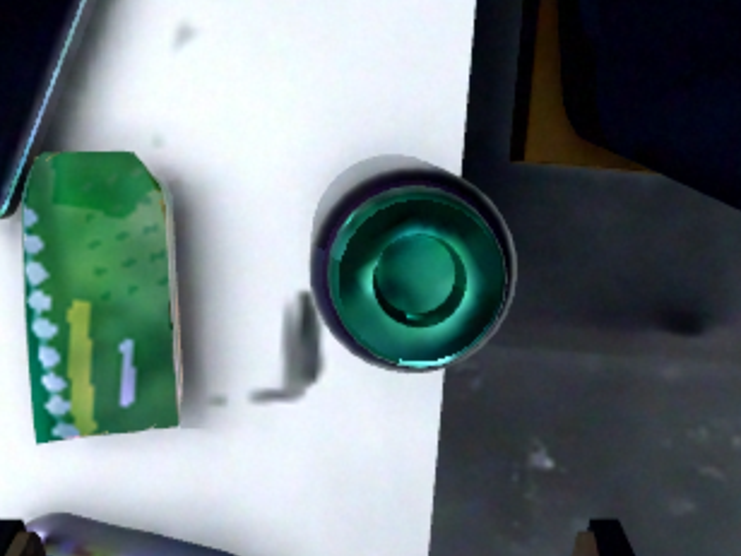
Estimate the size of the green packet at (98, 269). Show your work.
Real size ≈ 10.5 cm
Endpoints: (92, 151), (108, 435)
Apparent size = √((108 - 92)² + (435 - 151)²) = 284 px
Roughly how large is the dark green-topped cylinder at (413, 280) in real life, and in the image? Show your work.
Real size ≈ 6.2 cm
Endpoints: (413, 156), (413, 372)
Apparent size = 372 - 156 = 216 px
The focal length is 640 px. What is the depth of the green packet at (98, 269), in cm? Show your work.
Depth = focal length · real size / apparent size = 640 · 10.5 / 284 = 23.7 cm
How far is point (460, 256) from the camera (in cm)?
15.5
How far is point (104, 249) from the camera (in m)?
0.234
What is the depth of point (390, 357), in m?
0.155
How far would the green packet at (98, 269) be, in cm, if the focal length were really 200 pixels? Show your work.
Depth = focal length · real size / apparent size = 200 · 10.5 / 284 = 7.4 cm
